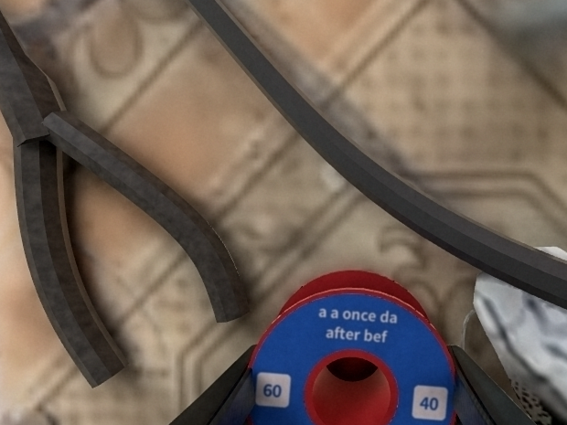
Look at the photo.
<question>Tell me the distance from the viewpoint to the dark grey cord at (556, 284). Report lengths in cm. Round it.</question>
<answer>~4 centimetres</answer>
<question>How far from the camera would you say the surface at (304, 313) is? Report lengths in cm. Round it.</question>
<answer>~8 centimetres</answer>
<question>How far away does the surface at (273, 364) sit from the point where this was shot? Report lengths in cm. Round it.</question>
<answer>~8 centimetres</answer>
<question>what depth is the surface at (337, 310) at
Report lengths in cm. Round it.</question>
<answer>~8 centimetres</answer>
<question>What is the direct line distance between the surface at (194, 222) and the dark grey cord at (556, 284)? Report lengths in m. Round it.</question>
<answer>~0.09 metres</answer>
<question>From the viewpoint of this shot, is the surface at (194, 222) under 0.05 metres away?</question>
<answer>No</answer>
